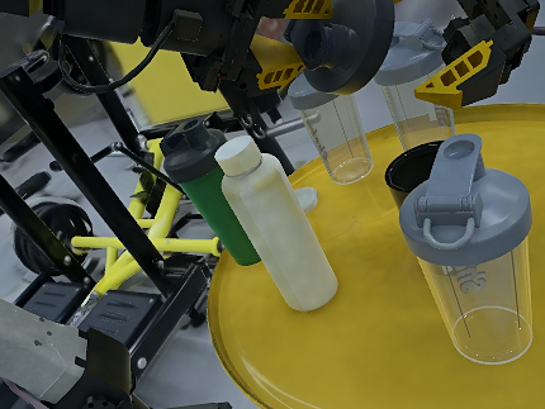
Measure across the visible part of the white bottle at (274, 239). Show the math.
Physical span ≈ 6.9 cm
Opposite edges: (256, 250), (307, 220)
Span in the image = √((307 - 256)² + (250 - 220)²) = 59 px
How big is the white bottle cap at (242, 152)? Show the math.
Physical span ≈ 4.2 cm
Opposite edges: (221, 167), (255, 144)
Span in the image = √((255 - 221)² + (167 - 144)²) = 41 px
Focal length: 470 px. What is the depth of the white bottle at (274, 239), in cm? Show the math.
Depth = focal length · physical span / span in the image = 470 · 6.9 / 59 = 55.0 cm
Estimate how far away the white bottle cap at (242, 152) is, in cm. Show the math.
Depth = focal length · physical span / span in the image = 470 · 4.2 / 41 = 48.1 cm
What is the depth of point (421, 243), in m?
0.362
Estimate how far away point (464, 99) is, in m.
0.398
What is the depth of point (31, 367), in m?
0.430
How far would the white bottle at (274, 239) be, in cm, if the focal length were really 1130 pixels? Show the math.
Depth = focal length · physical span / span in the image = 1130 · 6.9 / 59 = 132.2 cm
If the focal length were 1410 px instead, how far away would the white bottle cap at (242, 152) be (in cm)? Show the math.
Depth = focal length · physical span / span in the image = 1410 · 4.2 / 41 = 144.4 cm
